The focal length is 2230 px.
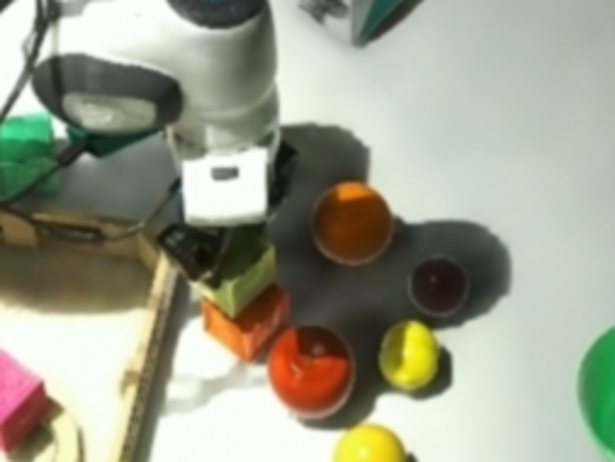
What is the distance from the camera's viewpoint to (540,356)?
190.3cm

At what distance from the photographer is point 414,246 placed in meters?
1.965

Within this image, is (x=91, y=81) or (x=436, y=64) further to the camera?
(x=436, y=64)

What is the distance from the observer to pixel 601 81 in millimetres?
2063

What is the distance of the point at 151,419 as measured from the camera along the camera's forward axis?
1.872 meters

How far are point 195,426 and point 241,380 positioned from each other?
58mm

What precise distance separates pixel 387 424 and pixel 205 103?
407mm

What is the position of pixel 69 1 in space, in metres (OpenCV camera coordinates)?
(-0.169, -0.163, 1.578)

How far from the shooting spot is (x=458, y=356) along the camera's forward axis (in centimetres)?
190.4

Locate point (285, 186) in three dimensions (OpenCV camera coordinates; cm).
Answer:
(-1.8, -3.6, 179.3)

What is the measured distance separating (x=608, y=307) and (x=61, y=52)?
0.602m

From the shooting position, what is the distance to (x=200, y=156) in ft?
5.360

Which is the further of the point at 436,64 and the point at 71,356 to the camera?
the point at 436,64

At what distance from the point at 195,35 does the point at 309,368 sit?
0.388 metres

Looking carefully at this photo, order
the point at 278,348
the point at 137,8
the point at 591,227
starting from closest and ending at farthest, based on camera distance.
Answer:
the point at 137,8
the point at 278,348
the point at 591,227

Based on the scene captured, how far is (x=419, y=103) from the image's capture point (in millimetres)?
2051

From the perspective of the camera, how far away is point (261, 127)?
162.9cm
